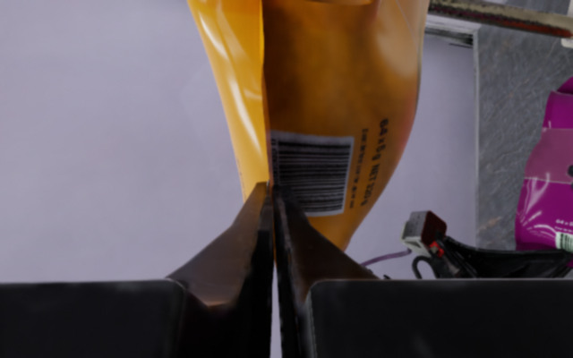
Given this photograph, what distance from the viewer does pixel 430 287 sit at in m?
0.04

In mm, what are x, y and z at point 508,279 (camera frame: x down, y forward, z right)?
(7, 36, 16)

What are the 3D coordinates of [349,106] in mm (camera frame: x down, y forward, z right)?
(-18, 124, 16)

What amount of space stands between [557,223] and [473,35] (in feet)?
1.94

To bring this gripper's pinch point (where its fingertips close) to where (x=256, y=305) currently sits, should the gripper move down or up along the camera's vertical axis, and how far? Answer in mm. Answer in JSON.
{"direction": "down", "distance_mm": 25}

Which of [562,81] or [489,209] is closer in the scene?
[562,81]

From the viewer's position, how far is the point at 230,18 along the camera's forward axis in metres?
0.11

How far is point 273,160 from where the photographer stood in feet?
0.47

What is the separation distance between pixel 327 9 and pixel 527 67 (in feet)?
2.49

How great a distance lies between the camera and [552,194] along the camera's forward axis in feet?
1.52

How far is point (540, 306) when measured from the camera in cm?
3.4

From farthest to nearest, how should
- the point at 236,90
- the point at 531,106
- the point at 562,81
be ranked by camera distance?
the point at 531,106
the point at 562,81
the point at 236,90

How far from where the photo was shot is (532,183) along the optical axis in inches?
18.73

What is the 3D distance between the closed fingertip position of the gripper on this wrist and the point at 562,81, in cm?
66.5

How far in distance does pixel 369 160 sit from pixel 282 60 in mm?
50

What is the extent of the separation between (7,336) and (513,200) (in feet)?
2.64

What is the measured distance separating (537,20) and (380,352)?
607 mm

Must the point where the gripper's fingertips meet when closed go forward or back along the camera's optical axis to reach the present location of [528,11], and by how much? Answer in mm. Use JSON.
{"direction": "forward", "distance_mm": 397}

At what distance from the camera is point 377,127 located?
13.5 centimetres

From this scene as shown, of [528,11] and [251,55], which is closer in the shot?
[251,55]

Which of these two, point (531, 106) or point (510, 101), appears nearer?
point (531, 106)

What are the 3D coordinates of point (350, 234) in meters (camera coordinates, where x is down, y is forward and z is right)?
(0.022, 0.192, 0.025)

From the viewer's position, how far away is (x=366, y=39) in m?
0.11

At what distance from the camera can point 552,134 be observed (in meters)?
0.47

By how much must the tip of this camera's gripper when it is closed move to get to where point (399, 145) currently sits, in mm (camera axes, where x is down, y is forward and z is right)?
(-11, 11, 40)

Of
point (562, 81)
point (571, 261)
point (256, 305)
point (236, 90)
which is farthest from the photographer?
point (562, 81)
